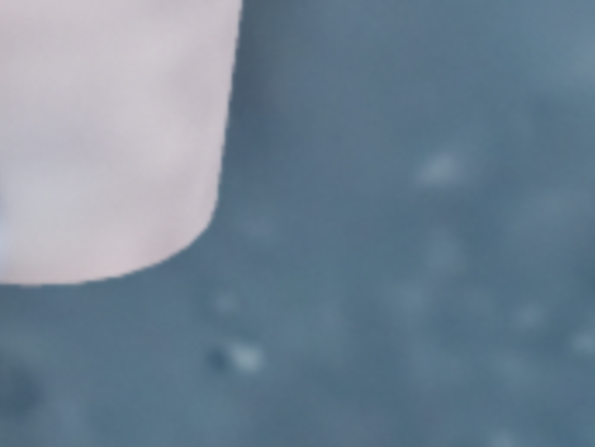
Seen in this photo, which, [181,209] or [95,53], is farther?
[181,209]

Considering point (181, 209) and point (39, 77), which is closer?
point (39, 77)

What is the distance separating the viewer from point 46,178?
272 mm

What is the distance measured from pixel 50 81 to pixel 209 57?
0.080ft

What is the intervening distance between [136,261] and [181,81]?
0.027 metres

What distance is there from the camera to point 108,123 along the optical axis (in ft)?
0.887

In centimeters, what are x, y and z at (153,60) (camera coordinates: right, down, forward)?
(-1.9, -2.1, 26.9)

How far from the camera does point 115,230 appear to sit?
28.0 cm

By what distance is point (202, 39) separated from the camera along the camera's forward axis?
27.4 cm

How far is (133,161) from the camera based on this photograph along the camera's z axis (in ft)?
0.904

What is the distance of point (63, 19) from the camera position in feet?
0.852

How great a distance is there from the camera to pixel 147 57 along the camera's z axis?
0.879 ft

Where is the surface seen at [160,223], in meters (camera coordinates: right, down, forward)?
(-0.019, 0.000, 0.285)

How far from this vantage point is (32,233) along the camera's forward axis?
0.277 m

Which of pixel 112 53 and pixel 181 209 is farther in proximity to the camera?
pixel 181 209

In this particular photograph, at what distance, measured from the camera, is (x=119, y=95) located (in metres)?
0.269

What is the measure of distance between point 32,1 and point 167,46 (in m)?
0.021

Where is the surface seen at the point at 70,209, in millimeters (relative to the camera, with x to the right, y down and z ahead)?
(-30, -2, 276)
